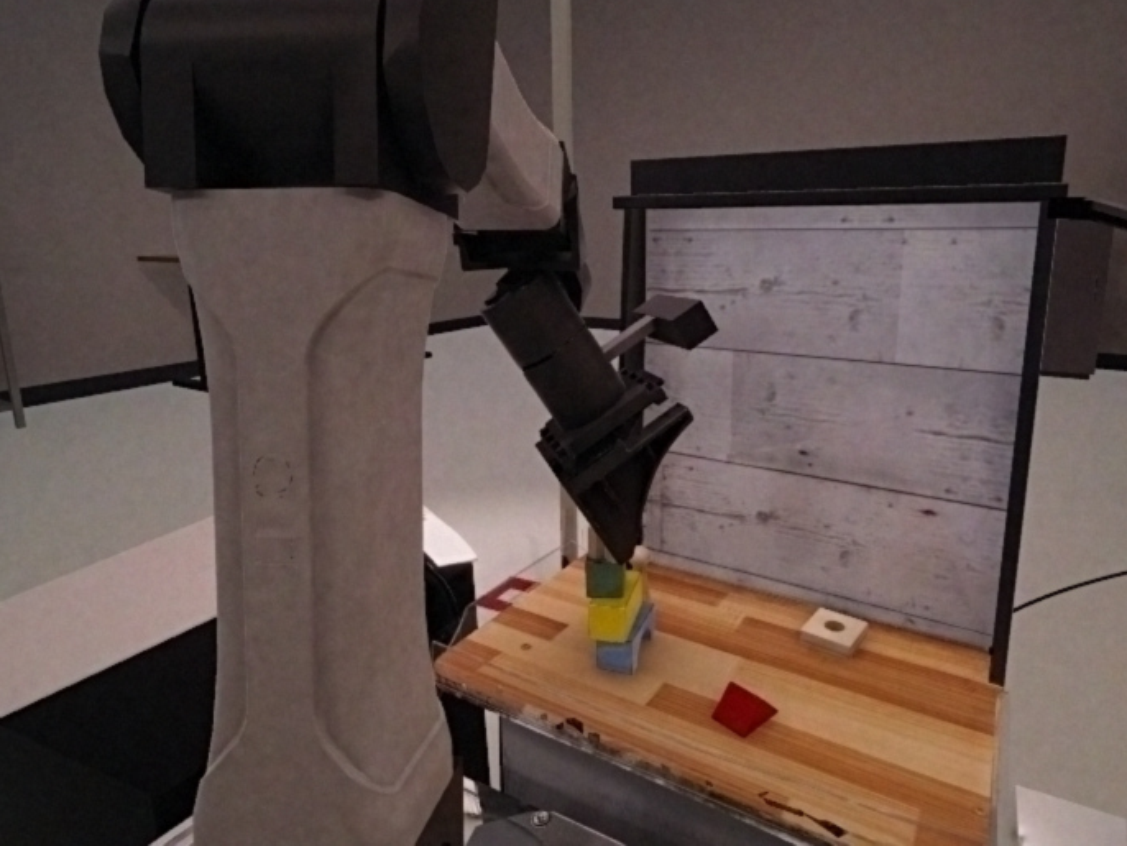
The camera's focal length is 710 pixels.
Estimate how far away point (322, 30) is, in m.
0.185
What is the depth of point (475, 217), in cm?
41.0
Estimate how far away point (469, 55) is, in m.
0.221
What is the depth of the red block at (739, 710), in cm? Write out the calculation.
Physical size ≈ 3.1 cm
Endpoints: (721, 698), (761, 724)
Size in the image = √((761 − 721)² + (724 − 698)²) = 48 px
Distance from the camera = focal length × physical size / size in the image = 710 × 3.1 / 48 = 45.9 cm
